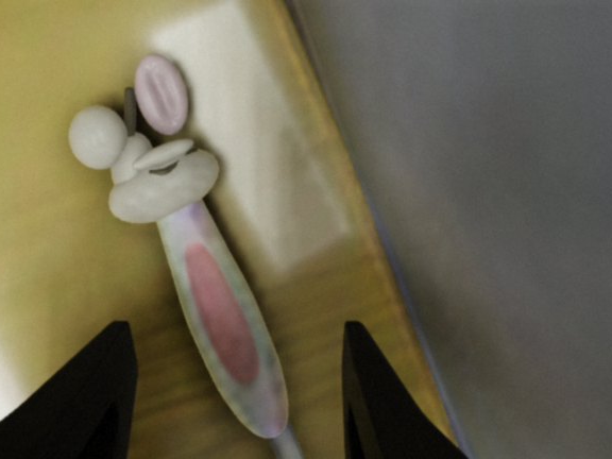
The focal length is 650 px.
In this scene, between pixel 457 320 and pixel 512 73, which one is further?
pixel 457 320

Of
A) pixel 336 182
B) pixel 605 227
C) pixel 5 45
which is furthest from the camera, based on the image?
pixel 336 182

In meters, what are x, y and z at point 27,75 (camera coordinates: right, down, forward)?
(-0.067, -0.037, 0.153)

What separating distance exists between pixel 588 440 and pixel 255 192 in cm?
9.6

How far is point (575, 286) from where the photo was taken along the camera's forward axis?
0.317 feet

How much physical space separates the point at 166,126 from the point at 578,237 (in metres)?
0.099

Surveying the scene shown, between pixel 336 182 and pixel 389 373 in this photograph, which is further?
pixel 336 182

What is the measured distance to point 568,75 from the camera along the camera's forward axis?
0.252ft

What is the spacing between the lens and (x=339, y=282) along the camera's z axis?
18.0cm

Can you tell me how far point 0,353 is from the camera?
157 mm

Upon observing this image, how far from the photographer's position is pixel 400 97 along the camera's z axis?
0.128 meters

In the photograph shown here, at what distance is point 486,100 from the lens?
3.82 inches

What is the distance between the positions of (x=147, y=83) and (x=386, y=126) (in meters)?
0.057

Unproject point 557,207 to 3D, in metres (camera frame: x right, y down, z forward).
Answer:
(0.035, -0.003, 0.092)

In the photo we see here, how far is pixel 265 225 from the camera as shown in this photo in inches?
6.78

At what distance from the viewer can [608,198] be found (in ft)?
0.262

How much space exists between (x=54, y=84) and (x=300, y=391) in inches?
4.03
